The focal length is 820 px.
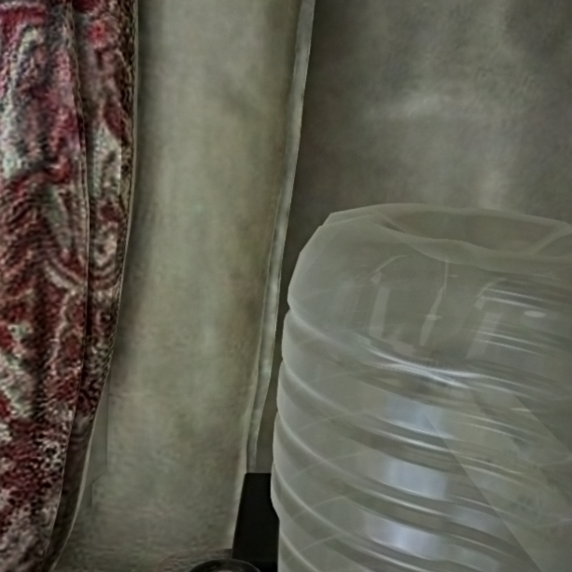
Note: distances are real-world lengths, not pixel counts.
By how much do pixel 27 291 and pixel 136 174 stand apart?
5.3 centimetres

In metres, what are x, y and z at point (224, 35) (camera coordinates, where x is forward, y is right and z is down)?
(0.269, -0.020, -0.083)

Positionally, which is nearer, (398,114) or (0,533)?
(0,533)

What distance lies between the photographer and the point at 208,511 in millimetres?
334

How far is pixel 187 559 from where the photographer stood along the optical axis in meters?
0.128

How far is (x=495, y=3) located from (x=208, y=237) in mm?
162

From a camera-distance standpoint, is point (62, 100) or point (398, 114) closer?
point (62, 100)

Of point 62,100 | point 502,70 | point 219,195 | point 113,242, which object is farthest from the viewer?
point 502,70

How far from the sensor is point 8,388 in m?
0.261

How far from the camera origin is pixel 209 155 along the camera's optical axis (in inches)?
10.96

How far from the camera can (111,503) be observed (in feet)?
1.051

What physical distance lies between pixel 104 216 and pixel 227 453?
119 millimetres

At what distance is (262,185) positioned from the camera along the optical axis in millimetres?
296

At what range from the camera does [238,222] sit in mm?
293

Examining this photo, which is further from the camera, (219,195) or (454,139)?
(454,139)

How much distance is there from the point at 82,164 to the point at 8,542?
0.133 meters

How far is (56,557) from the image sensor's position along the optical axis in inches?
11.89

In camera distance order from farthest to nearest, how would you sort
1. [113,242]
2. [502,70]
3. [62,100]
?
[502,70] > [113,242] > [62,100]

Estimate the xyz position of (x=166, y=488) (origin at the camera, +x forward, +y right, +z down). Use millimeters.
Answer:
(321, -47, 79)

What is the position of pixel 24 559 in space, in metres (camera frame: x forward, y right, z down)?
(0.284, -0.090, 0.094)

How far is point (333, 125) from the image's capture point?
37.0 cm

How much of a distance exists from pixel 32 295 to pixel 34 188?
1.35 inches

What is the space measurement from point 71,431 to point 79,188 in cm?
8.8
